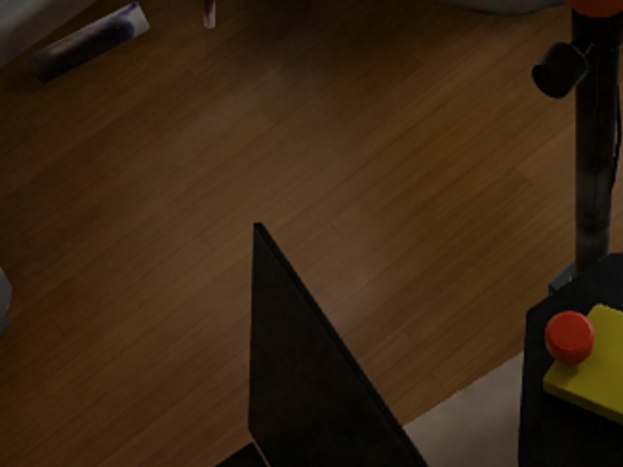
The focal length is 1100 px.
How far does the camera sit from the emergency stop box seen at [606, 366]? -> 0.89 m.
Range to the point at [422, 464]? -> 0.70 m.
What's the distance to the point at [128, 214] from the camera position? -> 2.22 m.
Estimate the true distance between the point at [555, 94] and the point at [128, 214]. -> 1.54 m.
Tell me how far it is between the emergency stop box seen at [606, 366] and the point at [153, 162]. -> 1.52 m.
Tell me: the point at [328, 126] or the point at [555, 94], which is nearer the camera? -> The point at [555, 94].
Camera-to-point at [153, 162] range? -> 2.28 m.
